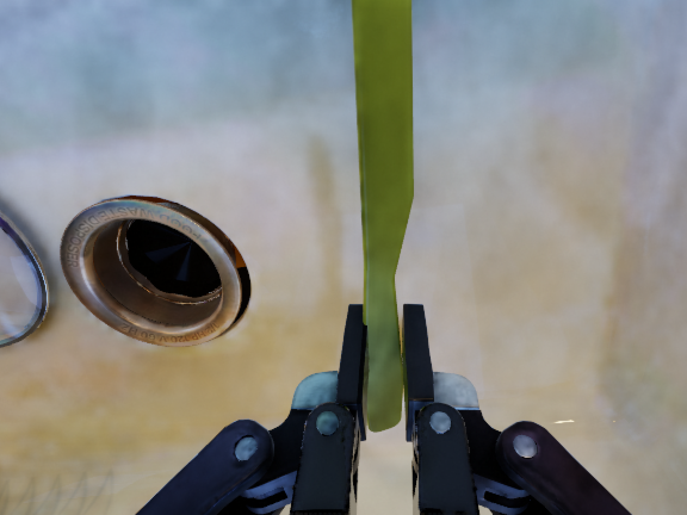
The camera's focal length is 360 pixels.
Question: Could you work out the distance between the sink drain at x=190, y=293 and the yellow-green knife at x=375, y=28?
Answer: Best guess: 281 millimeters.

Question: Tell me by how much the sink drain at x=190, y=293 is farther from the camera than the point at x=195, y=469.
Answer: Approximately 227 millimeters.

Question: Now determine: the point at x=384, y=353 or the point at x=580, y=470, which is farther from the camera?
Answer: The point at x=384, y=353 sits farther back.

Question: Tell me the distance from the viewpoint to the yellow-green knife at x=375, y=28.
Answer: 71 millimeters or so.

